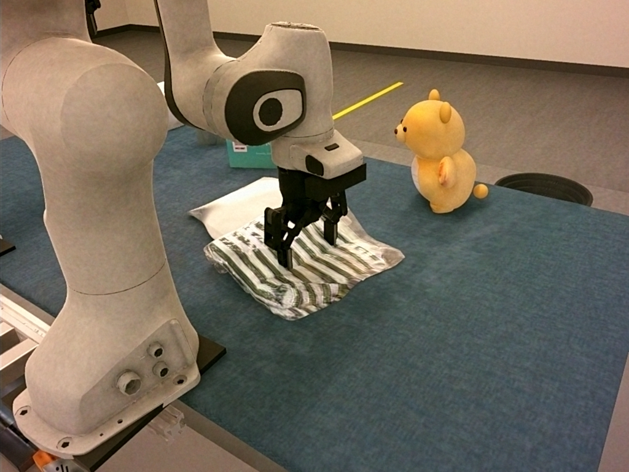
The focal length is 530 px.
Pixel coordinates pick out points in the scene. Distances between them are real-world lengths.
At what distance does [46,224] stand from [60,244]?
2.5 centimetres

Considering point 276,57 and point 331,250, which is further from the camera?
point 331,250

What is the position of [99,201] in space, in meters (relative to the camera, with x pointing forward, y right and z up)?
(0.485, -0.198, 0.031)

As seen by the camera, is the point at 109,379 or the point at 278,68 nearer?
the point at 109,379

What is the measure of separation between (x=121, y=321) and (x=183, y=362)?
4.12 inches

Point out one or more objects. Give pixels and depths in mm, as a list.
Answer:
- yellow bear toy (425, 129): 900 mm

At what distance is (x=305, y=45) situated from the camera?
2.035 feet

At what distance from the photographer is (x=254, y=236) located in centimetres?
82.8

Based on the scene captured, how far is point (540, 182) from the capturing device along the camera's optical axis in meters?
2.46

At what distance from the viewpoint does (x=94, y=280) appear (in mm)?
545

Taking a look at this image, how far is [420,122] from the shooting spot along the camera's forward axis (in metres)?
0.90

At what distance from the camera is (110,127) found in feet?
1.34

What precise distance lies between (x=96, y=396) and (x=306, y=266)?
0.34 m

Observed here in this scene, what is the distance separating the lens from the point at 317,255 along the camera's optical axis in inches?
32.13

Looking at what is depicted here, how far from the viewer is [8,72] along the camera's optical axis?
454 mm

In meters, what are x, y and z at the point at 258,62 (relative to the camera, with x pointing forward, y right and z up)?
(0.599, -0.063, 0.197)

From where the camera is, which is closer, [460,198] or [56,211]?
[56,211]

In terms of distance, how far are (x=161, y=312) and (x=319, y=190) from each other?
9.48 inches
